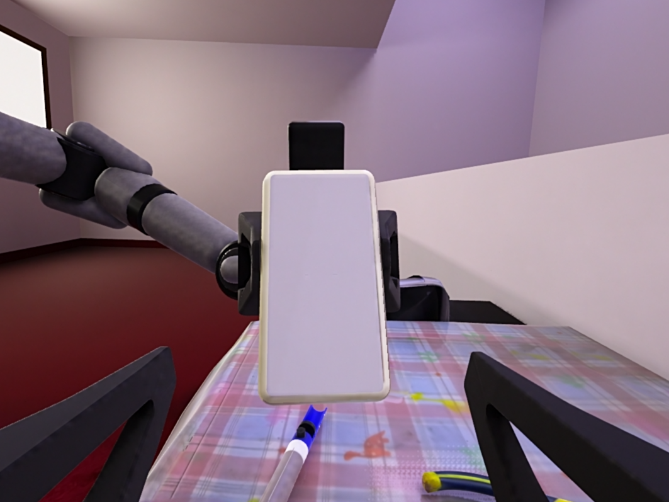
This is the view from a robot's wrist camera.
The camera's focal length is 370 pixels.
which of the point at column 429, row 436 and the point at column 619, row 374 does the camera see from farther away The point at column 619, row 374 sits farther back.
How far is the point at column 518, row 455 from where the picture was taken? I'd say 96 millimeters.
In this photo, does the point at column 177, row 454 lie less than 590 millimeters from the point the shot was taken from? Yes
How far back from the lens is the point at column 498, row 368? Roughly 98 millimeters from the viewpoint.
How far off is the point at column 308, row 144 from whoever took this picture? Close to 269 millimeters.
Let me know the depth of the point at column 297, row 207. About 178 millimeters.
